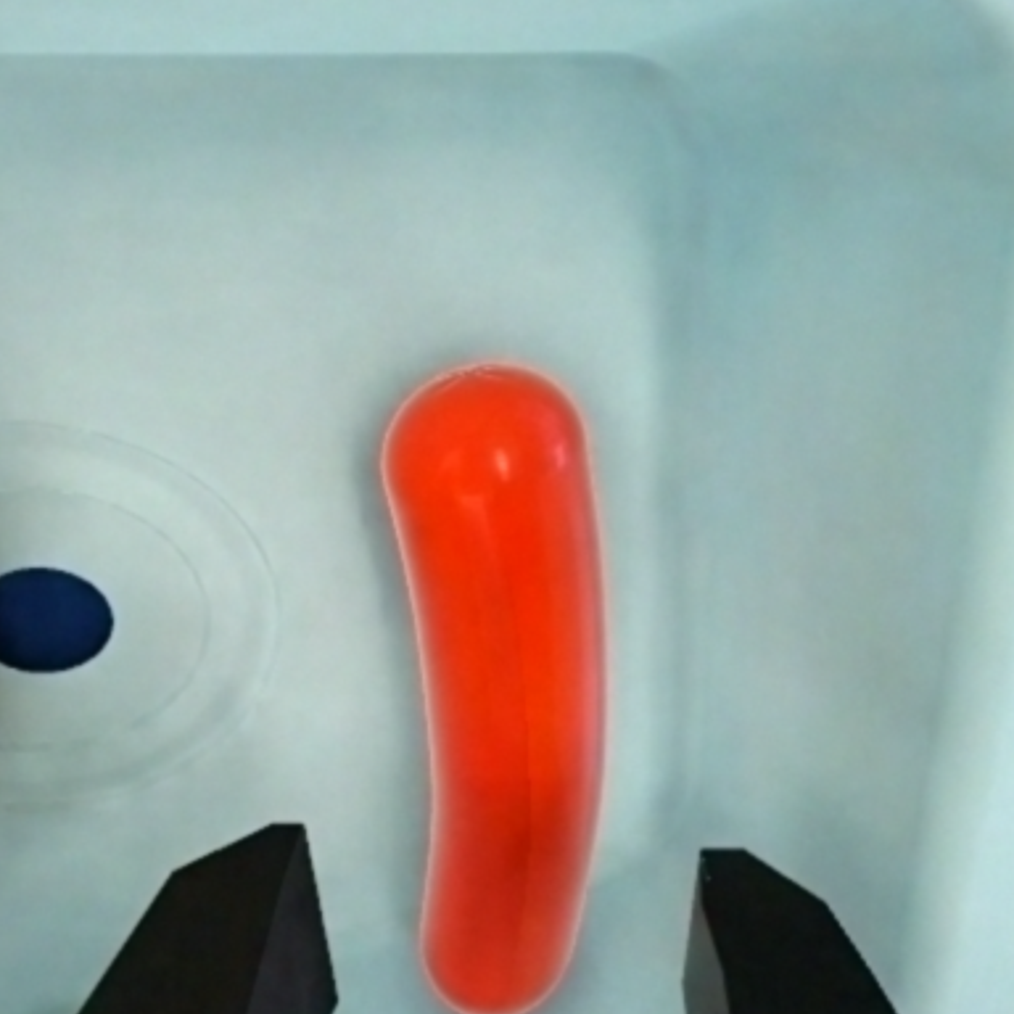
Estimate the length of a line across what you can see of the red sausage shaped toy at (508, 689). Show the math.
True span ≈ 2.6 cm
Endpoints: (425, 696), (606, 682)
Span in the image = √((606 − 425)² + (696 − 682)²) = 182 px
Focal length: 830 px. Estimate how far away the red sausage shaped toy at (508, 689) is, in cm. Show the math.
Distance from the camera = focal length × true span ÷ span in the image = 830 × 2.6 ÷ 182 = 11.9 cm
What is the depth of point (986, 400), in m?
0.081
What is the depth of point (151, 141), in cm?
10.2
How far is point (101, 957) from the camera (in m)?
0.140
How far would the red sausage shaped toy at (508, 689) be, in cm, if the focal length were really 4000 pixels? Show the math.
Distance from the camera = focal length × true span ÷ span in the image = 4000 × 2.6 ÷ 182 = 57.1 cm
